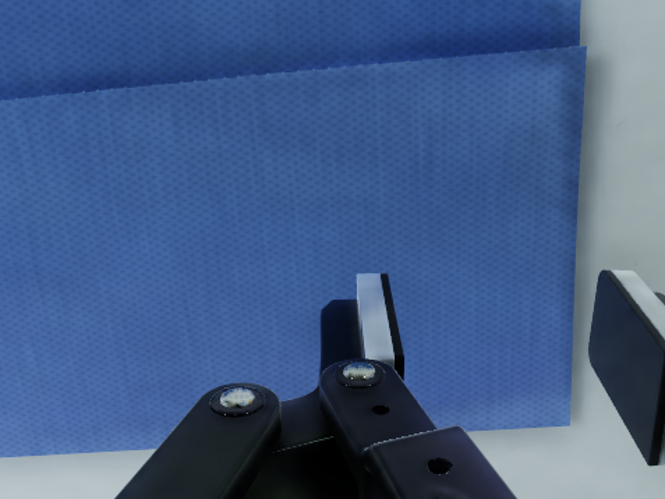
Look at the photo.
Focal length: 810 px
[request] Give me the difference in range between the spot at (589, 312) and the spot at (648, 397), the first being farther.
[reply] by 3.6 inches
[request] i need the depth for the spot at (232, 453)
[reply] Close to 4.1 inches.
[request] For this image, determine the depth of the spot at (48, 342).
[reply] I'd estimate 8.9 inches.
[request] Compute the norm of the vector from the spot at (48, 342) to the spot at (98, 82).
[reply] The distance is about 2.9 inches.
[request] Please tell me the depth of the spot at (98, 82) as seen from the camera.
[reply] It's roughly 8.0 inches from the lens.
[request] How far does the spot at (116, 307) lie from the point of view of this shot?
[reply] The depth is 8.8 inches.
